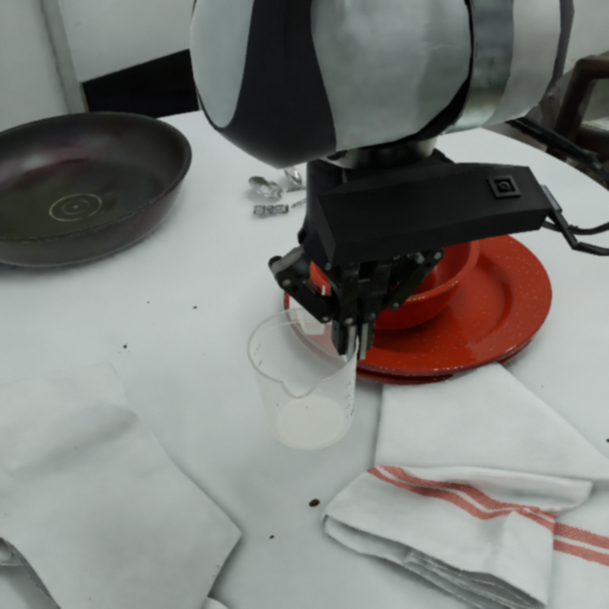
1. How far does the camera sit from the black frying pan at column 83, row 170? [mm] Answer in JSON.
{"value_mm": 1149}
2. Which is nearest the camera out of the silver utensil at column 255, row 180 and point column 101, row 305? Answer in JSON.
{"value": "point column 101, row 305"}
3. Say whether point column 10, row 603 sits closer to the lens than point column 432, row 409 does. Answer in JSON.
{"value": true}
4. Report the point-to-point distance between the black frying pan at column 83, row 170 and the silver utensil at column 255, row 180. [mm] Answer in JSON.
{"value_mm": 248}
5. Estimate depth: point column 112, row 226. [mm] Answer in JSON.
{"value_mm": 941}
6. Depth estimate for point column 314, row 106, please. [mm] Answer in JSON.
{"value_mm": 364}
